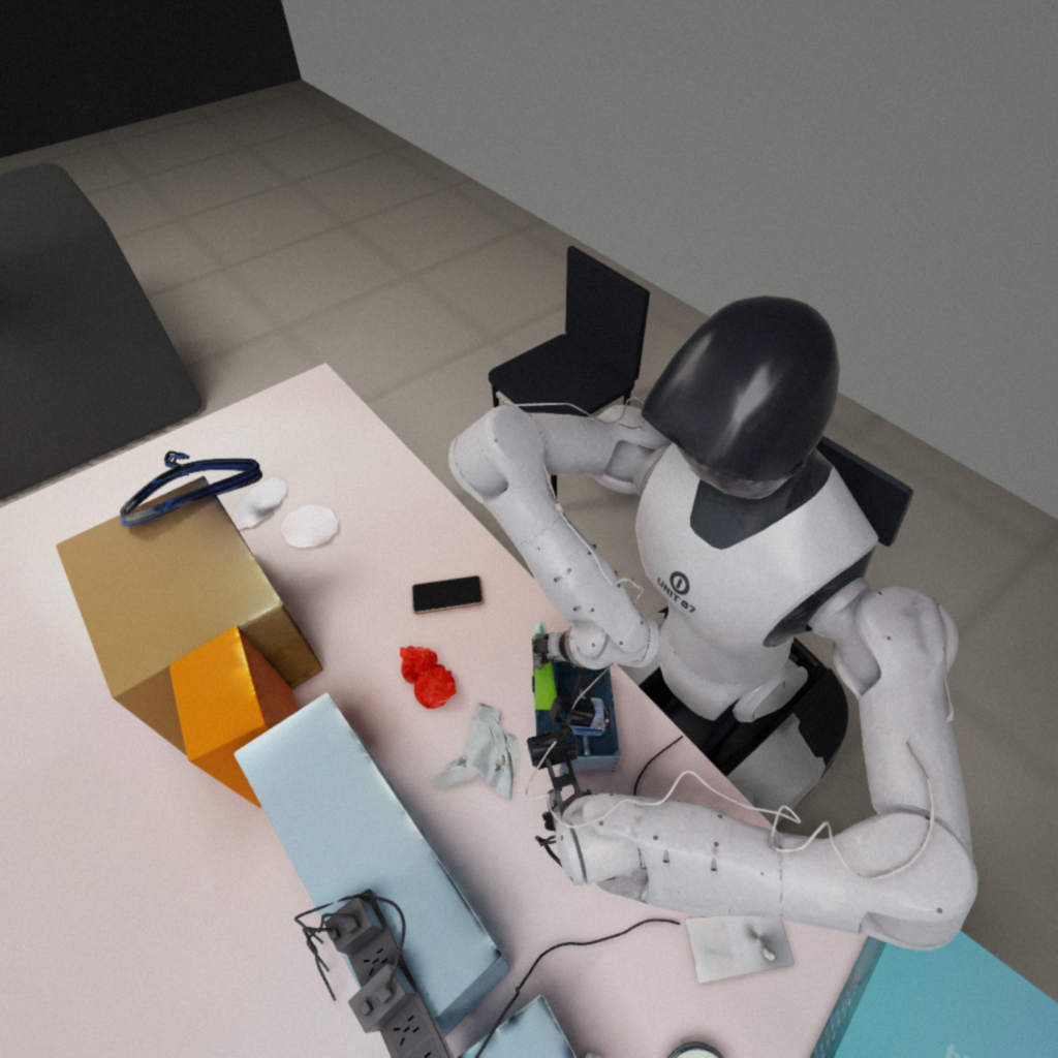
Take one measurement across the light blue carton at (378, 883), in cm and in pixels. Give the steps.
Real size: about 48.9 cm
Endpoints: (274, 726), (466, 1015)
Apparent size = sqrt((466 - 274)^2 + (1015 - 726)^2) = 347 px
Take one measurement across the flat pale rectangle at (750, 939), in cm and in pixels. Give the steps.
Real size: about 15.8 cm
Endpoints: (692, 951), (786, 933)
Apparent size = sqrt((786 - 692)^2 + (951 - 933)^2) = 96 px
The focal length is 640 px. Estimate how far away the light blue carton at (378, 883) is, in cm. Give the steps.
Distance = focal length * real size / apparent size = 640 * 48.9 / 347 = 90.2 cm
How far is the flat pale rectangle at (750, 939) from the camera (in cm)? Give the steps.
Distance = focal length * real size / apparent size = 640 * 15.8 / 96 = 105.3 cm
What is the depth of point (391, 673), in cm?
136.1
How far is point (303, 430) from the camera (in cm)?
183.6
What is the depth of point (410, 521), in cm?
161.8
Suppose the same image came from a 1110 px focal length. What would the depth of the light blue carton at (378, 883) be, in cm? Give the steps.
Distance = focal length * real size / apparent size = 1110 * 48.9 / 347 = 156.4 cm
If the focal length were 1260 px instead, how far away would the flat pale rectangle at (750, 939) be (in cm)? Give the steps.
Distance = focal length * real size / apparent size = 1260 * 15.8 / 96 = 207.4 cm
